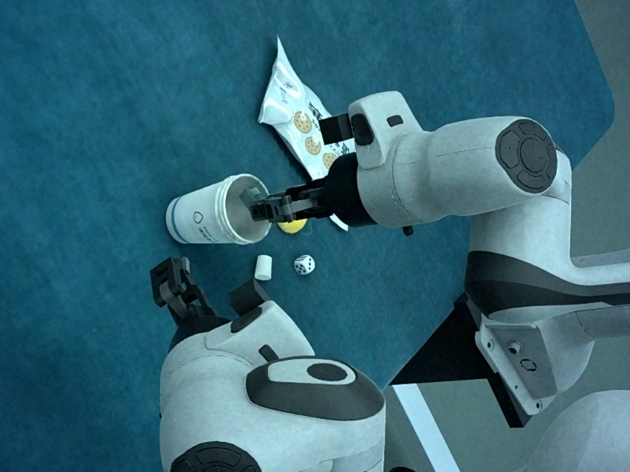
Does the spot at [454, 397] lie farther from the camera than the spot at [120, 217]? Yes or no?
Yes.
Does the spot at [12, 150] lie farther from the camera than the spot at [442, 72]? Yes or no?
No.
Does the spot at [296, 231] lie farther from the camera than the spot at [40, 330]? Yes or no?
Yes.
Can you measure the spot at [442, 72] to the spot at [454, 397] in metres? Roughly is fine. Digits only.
1.2
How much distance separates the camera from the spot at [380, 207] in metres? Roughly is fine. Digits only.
1.4
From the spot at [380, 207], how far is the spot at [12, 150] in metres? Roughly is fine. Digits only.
0.4
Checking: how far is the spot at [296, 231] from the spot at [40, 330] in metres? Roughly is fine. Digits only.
0.4
